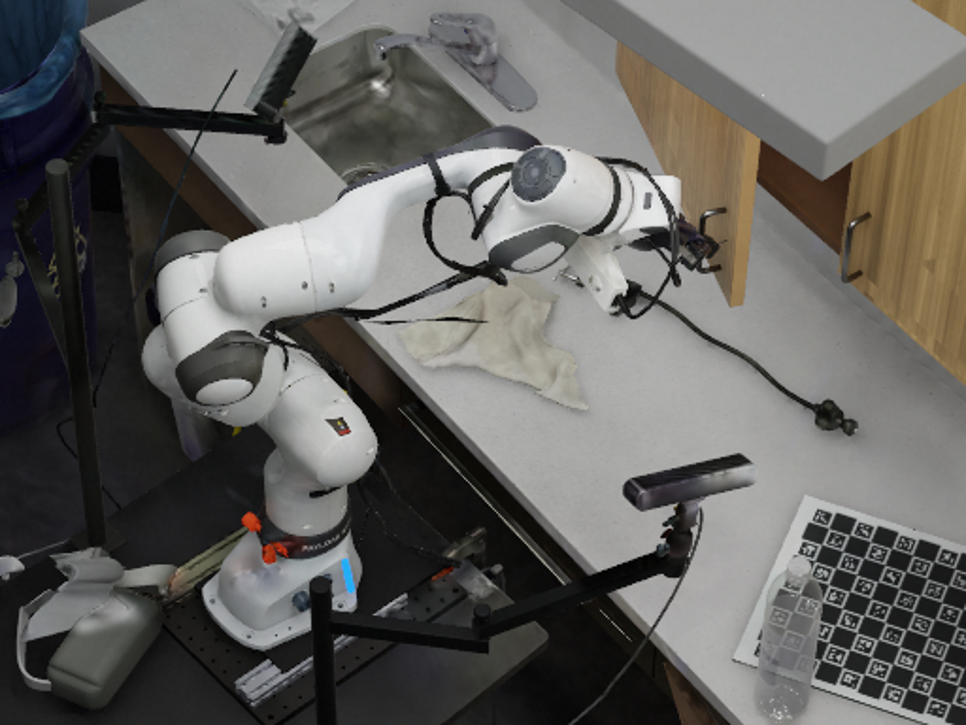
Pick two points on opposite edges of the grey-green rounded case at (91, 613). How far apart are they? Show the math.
True size ≈ 20.6 cm
Edges: (67, 700), (108, 553)
Size in pixels = √((108 − 67)² + (700 − 553)²) = 153 px
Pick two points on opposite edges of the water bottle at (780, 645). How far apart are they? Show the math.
True size ≈ 7.2 cm
Edges: (760, 643), (816, 650)
Size in pixels = √((816 − 760)² + (650 − 643)²) = 56 px
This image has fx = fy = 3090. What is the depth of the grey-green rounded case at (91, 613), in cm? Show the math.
Depth = focal length × true size / size in pixels = 3090 × 20.6 / 153 = 416.0 cm
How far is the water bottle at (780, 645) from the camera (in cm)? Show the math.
Depth = focal length × true size / size in pixels = 3090 × 7.2 / 56 = 397.3 cm
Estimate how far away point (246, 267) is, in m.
3.622
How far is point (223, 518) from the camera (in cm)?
438.0
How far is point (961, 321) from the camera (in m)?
3.753
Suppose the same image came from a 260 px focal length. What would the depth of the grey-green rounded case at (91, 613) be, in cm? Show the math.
Depth = focal length × true size / size in pixels = 260 × 20.6 / 153 = 35.0 cm
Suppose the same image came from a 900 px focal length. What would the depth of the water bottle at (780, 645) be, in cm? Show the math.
Depth = focal length × true size / size in pixels = 900 × 7.2 / 56 = 115.7 cm
